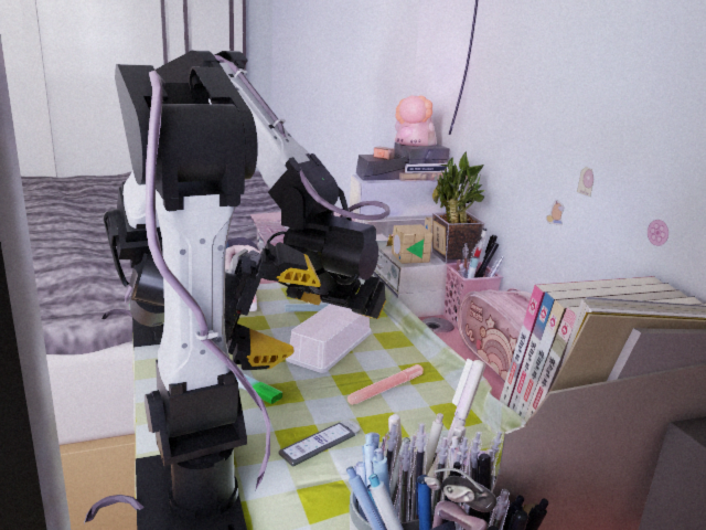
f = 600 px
Seen from the camera, the pink figurine at pixel 424,135 lies at a depth of 1152 millimeters.
Comparing the book at pixel 527,395 and the pen at pixel 363,491, the smaller distance from the camera belongs to the pen.
The range from the camera to the spot at 55,407 is 1230 millimeters.
The segment joining the pen at pixel 363,491 and the book at pixel 527,395 has a length of 287 millimeters.
distance from the spot at 406,33 to the pink figurine at pixel 424,135 is roughly 314 millimeters
